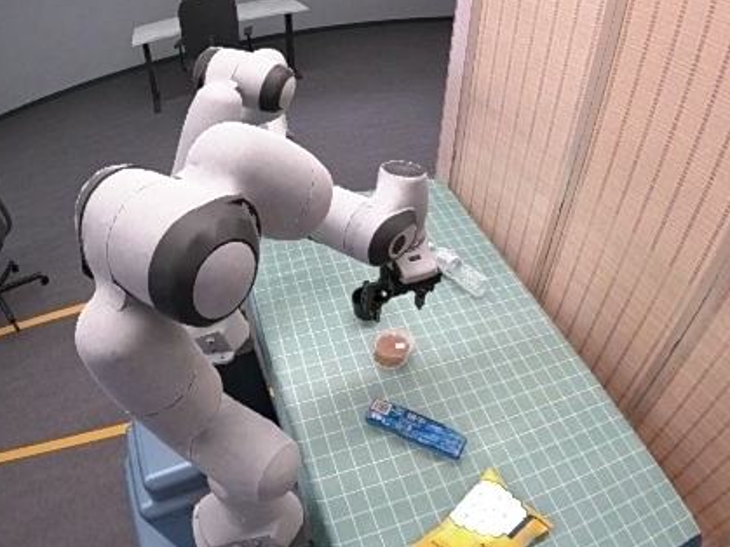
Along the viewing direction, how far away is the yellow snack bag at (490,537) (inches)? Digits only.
30
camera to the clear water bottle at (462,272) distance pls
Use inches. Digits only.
51
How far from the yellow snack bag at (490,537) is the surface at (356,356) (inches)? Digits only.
21
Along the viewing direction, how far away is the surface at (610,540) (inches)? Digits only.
31
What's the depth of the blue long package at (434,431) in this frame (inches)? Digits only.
38
